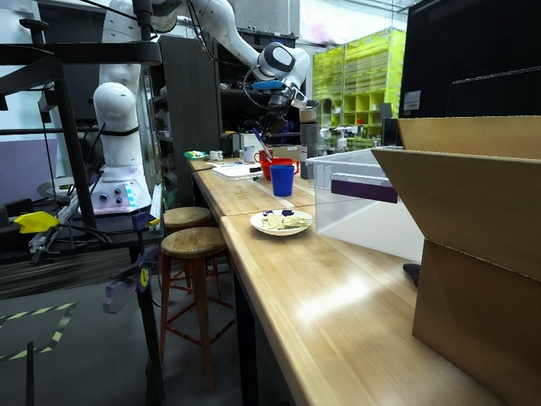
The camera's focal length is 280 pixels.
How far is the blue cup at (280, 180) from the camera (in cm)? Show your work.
Actual span ≈ 7.2 cm
Edge pixels: (271, 180), (293, 180)
Span in pixels = 293 - 271 = 22 px
Distance = focal length * actual span / span in pixels = 280 * 7.2 / 22 = 91.6 cm
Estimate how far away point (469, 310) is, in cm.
25.0
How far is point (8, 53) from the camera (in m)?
0.403
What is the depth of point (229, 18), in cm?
89.6
